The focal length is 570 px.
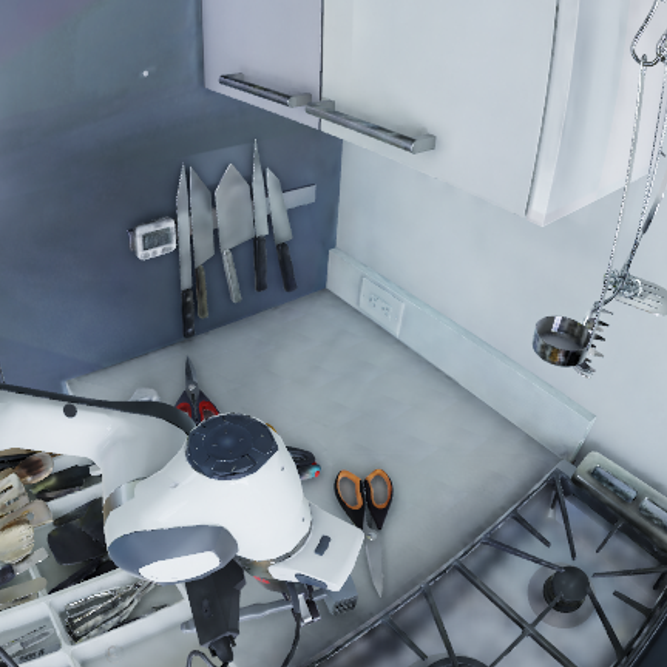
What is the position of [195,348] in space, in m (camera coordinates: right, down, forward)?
(-0.272, 0.031, 1.100)

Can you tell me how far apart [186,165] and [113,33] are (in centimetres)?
26.8

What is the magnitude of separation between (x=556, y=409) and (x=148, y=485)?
0.707 meters

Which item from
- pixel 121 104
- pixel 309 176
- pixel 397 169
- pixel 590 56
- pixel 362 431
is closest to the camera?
pixel 590 56

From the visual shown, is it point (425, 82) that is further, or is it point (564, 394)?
point (564, 394)

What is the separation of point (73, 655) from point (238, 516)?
0.506 metres

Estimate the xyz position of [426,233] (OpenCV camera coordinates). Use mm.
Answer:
(177, -181, 1043)

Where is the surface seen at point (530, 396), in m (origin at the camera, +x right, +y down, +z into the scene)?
(0.343, 0.114, 0.948)

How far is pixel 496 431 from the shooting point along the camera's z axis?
3.220ft

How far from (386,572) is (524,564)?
0.222m

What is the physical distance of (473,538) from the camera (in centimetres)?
80.1

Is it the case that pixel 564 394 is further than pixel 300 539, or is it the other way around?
pixel 564 394

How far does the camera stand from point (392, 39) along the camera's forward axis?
1.738 ft

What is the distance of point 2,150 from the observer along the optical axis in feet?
2.259

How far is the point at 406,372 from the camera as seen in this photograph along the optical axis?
3.592ft

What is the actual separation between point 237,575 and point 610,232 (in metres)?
0.658

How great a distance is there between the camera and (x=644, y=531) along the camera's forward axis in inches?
29.80

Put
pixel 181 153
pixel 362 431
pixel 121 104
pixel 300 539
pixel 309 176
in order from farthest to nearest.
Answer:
pixel 309 176 → pixel 362 431 → pixel 181 153 → pixel 121 104 → pixel 300 539

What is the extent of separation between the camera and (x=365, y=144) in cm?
62.5

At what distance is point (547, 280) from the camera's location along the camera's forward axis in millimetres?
870

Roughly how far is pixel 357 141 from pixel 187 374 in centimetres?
57.5

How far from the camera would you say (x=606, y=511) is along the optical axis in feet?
2.596

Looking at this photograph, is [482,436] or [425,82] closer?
[425,82]
